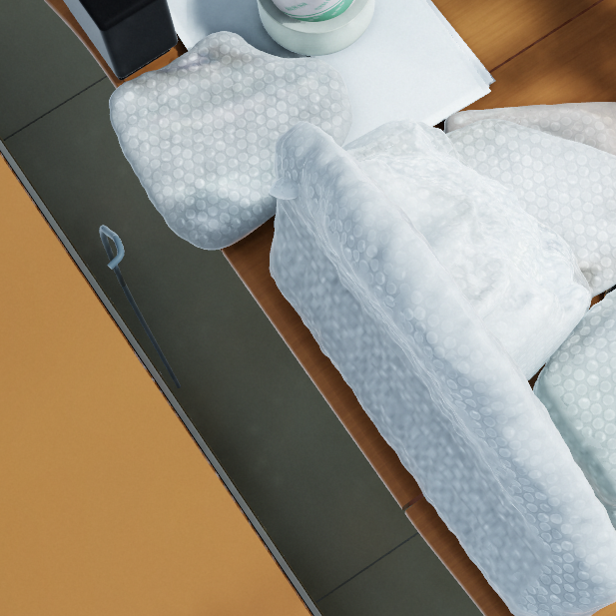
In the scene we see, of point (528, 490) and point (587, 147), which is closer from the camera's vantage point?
point (528, 490)

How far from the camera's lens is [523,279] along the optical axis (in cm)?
123.3

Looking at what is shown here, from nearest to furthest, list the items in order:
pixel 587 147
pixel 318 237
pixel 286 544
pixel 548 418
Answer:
1. pixel 548 418
2. pixel 318 237
3. pixel 587 147
4. pixel 286 544

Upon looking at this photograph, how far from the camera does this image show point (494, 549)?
1.28 m

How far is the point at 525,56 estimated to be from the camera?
151.0 centimetres

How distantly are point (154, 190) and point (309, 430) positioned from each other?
79.2cm

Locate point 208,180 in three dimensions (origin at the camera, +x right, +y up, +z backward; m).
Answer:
(-0.089, 0.114, -1.448)

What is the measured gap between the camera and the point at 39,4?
94.32 inches

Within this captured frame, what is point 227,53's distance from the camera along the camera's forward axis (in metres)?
1.48

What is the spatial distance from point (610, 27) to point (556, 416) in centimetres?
41.8

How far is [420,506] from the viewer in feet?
4.55

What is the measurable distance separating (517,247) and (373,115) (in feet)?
0.87

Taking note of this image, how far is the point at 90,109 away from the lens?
2341 millimetres

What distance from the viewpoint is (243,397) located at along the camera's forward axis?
7.217ft

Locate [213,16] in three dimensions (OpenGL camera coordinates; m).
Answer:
(-0.088, 0.272, -1.526)

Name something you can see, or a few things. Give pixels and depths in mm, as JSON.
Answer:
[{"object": "small black speaker", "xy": [140, 37], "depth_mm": 1438}]

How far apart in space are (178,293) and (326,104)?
82.7cm

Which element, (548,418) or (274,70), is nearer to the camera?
(548,418)
